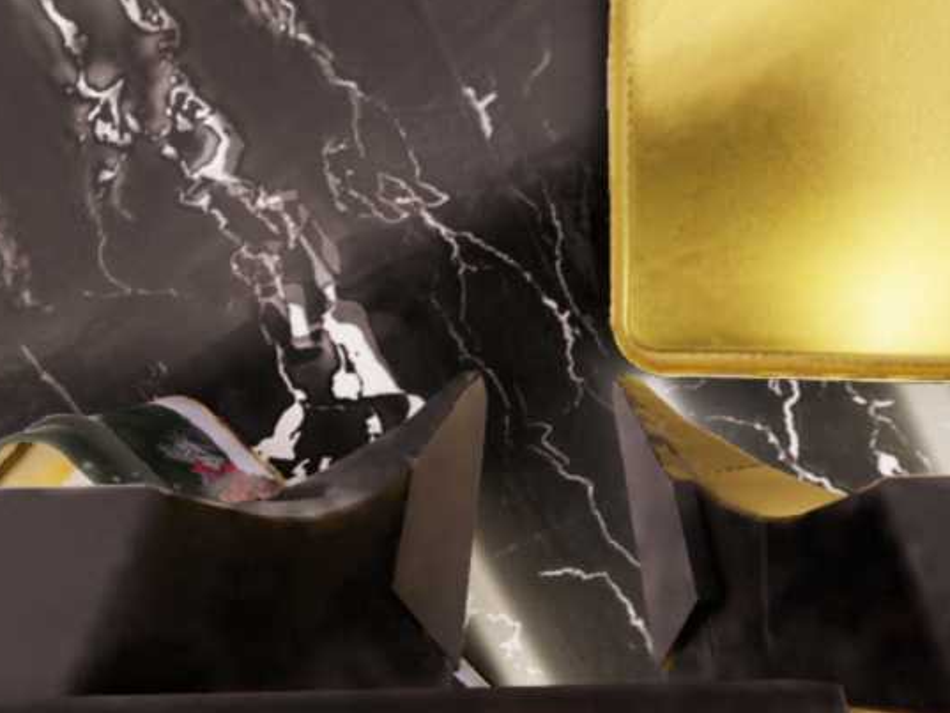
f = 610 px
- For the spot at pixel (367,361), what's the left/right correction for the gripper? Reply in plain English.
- Maybe 5.5 cm left.
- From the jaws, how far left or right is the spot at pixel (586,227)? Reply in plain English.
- It's 1.3 cm right.
